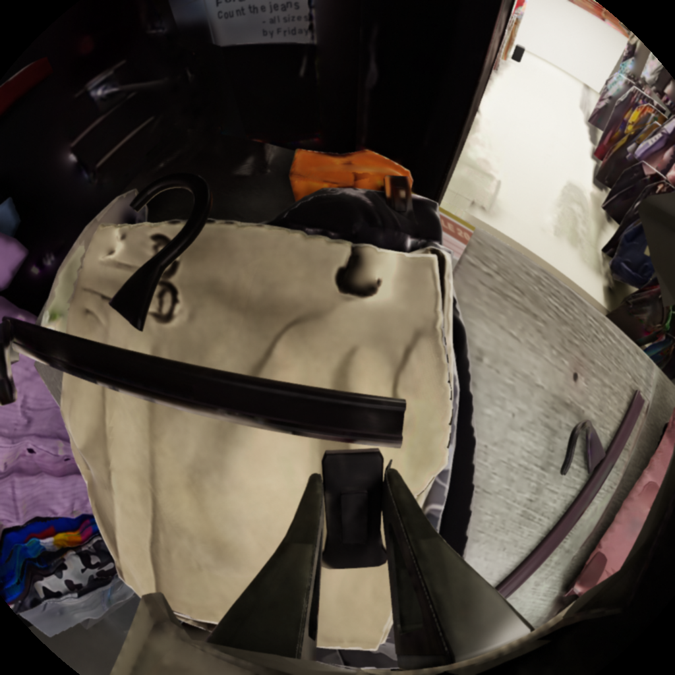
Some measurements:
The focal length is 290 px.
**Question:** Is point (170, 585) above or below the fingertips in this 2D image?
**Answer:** Point (170, 585) appears below the fingertips in the 2D image.

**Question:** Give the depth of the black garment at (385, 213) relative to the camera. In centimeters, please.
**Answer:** The z-distance from the camera to the black garment at (385, 213) is 20 centimeters.

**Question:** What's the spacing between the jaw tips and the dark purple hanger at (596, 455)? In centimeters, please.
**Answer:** Straight-line range from the fingertips to the dark purple hanger at (596, 455): 30 centimeters.

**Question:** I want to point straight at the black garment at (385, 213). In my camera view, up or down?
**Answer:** Seen from the hand camera, aiming at the black garment at (385, 213) calls for a shift up.

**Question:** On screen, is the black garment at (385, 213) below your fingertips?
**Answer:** No.

